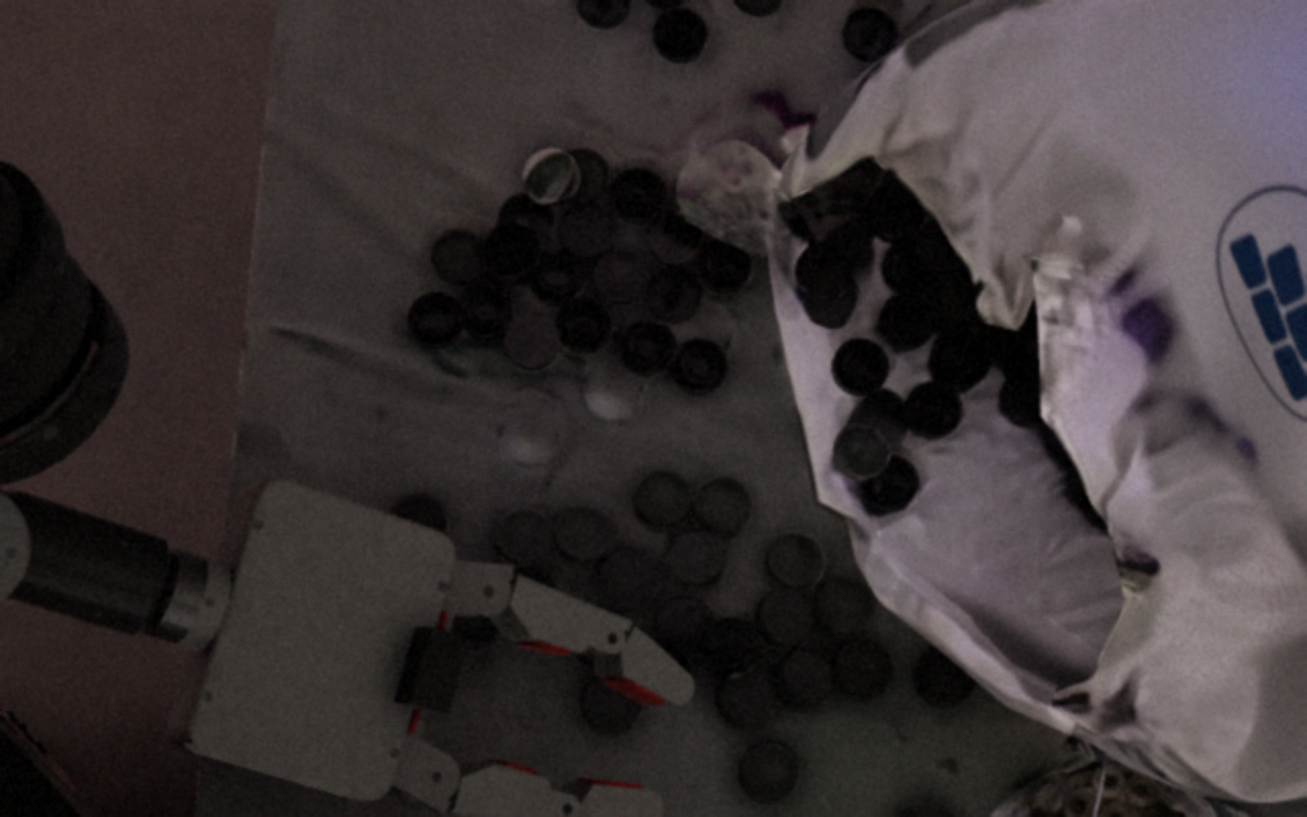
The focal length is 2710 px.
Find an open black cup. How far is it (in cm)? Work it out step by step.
Pixel: (709, 366)
Edges: (698, 337), (698, 395)
Apparent span = 395 − 337 = 58 px
Physical span ≈ 3.6 cm
Depth = focal length × physical span / apparent span = 2710 × 3.6 / 58 = 168.2 cm
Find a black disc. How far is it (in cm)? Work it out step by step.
Pixel: (521, 254)
Edges: (481, 251), (541, 251)
Apparent span = 541 − 481 = 60 px
Physical span ≈ 3.5 cm
Depth = focal length × physical span / apparent span = 2710 × 3.5 / 60 = 158.1 cm
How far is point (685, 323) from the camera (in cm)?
161.6
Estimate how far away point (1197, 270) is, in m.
1.528
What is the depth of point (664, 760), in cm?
154.7
